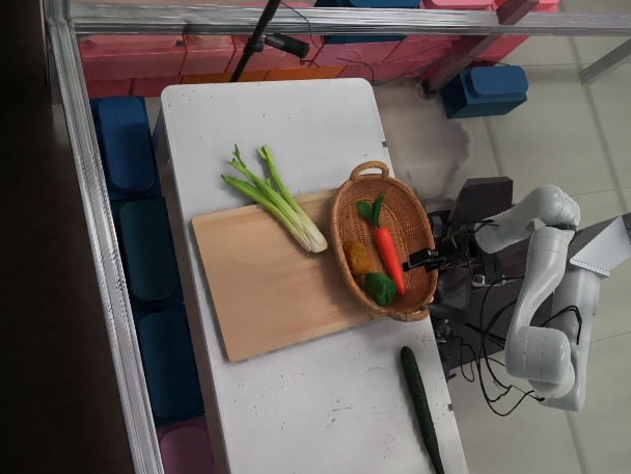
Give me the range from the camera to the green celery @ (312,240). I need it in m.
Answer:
1.54 m
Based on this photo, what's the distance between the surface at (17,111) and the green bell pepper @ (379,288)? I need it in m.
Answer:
1.29 m
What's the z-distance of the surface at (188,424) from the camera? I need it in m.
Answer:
1.63 m
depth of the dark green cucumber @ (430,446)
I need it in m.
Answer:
1.54 m
